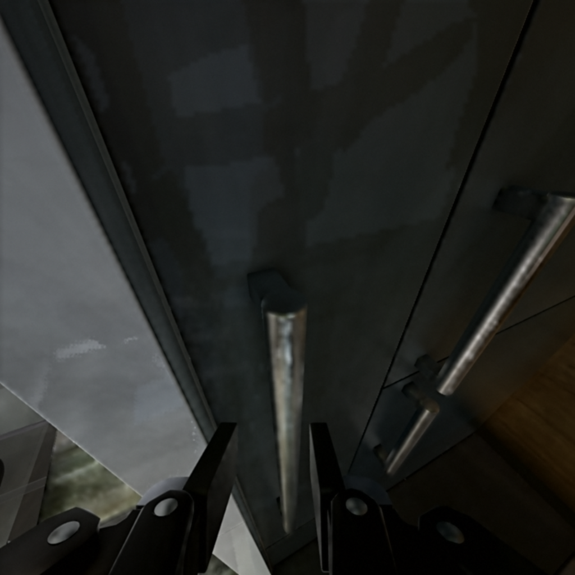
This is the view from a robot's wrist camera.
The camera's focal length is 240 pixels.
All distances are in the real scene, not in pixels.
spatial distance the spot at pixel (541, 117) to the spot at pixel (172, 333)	21 cm
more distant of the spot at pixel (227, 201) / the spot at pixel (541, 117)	The spot at pixel (541, 117)
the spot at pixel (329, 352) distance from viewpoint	16 cm
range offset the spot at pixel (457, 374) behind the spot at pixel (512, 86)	9 cm
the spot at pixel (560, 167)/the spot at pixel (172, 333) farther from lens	The spot at pixel (560, 167)
